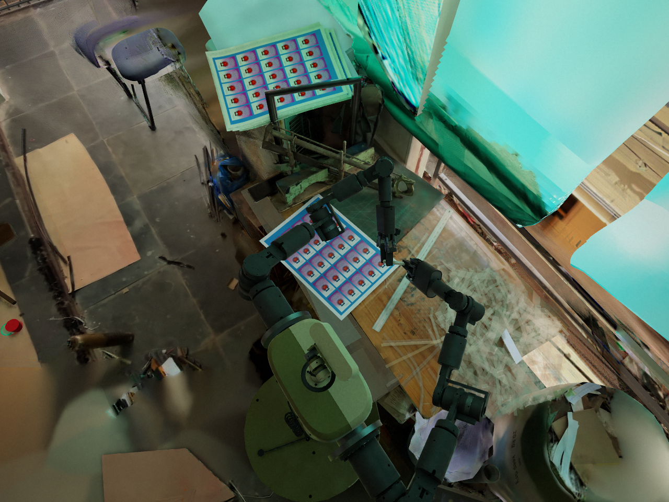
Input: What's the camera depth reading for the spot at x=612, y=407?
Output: roughly 5 ft
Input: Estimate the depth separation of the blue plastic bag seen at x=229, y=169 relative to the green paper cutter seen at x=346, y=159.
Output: roughly 3 ft
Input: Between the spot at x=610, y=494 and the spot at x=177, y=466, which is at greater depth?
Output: the spot at x=177, y=466
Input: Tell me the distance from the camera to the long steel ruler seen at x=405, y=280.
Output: roughly 6 ft
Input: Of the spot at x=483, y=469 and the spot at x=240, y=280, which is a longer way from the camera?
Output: the spot at x=483, y=469
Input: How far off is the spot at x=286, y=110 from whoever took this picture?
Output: roughly 6 ft
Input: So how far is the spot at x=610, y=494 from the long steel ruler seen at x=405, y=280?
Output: roughly 3 ft
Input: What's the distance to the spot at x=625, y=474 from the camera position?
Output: roughly 5 ft
